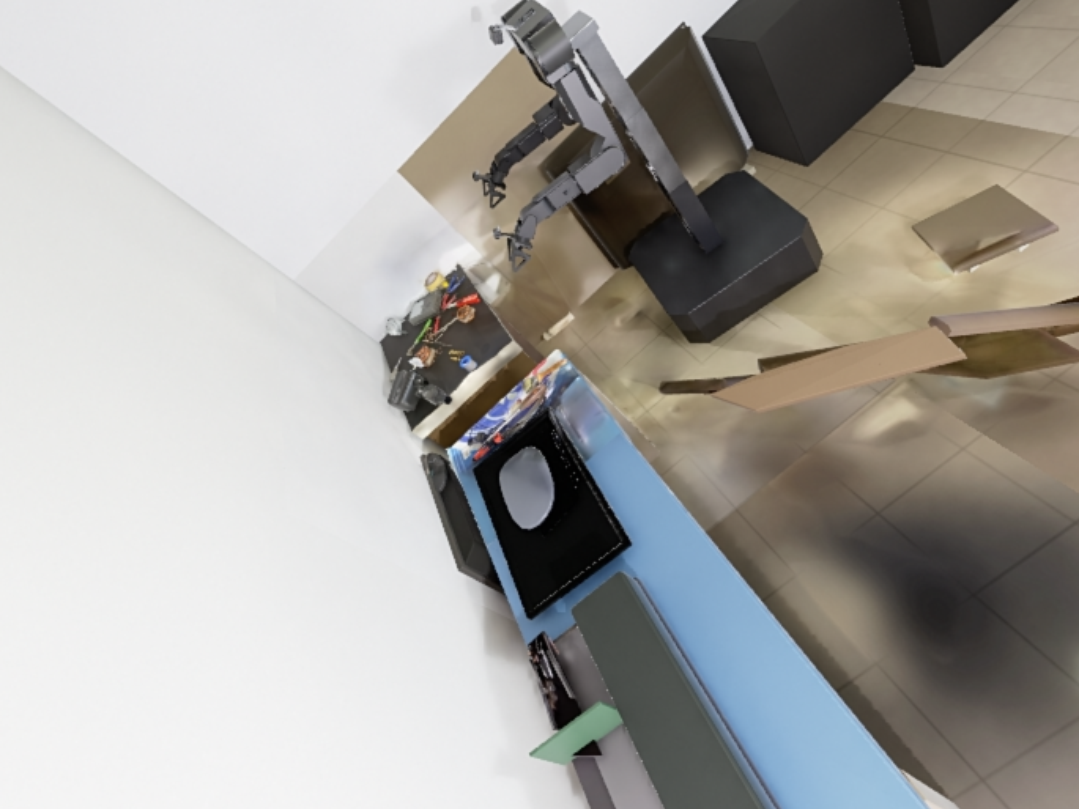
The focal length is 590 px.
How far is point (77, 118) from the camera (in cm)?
201.1
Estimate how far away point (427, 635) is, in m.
1.423
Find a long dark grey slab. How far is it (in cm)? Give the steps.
Position in the image: (621, 652)
Edges: (581, 784), (716, 701)
Span in the image = √((716 - 581)² + (784 - 701)²) = 158 px
Physical span ≈ 33.3 cm
Depth = focal length × physical span / span in the image = 590 × 33.3 / 158 = 124.3 cm
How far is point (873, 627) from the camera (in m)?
1.643
